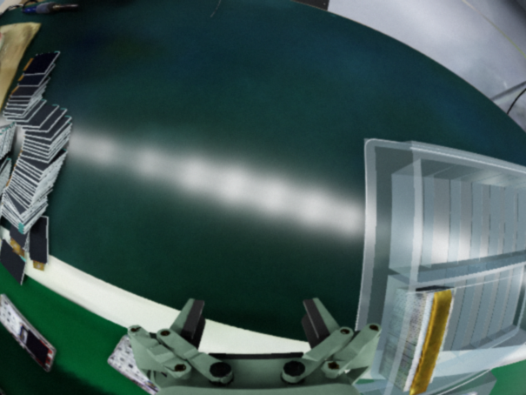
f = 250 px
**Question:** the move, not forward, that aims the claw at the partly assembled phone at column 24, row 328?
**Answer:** 13.4 inches left; 4.1 inches down

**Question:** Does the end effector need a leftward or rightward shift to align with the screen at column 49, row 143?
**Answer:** Left

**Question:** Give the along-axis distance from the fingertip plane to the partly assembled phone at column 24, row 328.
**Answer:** Roughly 1.1 inches

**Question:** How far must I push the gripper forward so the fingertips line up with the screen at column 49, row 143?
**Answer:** Roughly 1.5 inches

